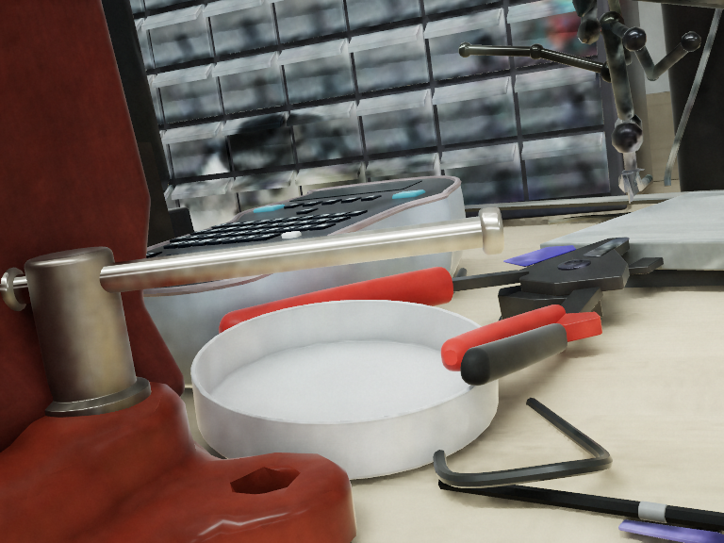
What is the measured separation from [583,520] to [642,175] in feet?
1.815

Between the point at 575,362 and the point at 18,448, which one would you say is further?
the point at 575,362

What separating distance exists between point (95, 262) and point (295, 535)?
0.064 m

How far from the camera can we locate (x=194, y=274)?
16.7 cm

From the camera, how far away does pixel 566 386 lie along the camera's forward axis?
24.4 centimetres

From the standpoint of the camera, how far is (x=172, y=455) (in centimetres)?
17.1

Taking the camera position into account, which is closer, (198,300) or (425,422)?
(425,422)

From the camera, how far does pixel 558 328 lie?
0.260 m

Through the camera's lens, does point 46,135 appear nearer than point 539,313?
Yes

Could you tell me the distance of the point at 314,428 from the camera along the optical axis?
0.630 feet

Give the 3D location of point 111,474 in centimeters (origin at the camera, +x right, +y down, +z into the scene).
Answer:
(-4.6, 3.8, 16.1)

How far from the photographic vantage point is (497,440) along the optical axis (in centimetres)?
21.1

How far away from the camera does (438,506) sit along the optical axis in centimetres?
18.0

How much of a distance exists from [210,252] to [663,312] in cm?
19.9

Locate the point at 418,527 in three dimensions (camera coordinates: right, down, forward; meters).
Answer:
(0.011, 0.051, 0.172)

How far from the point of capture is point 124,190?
213mm

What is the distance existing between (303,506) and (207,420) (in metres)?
0.058
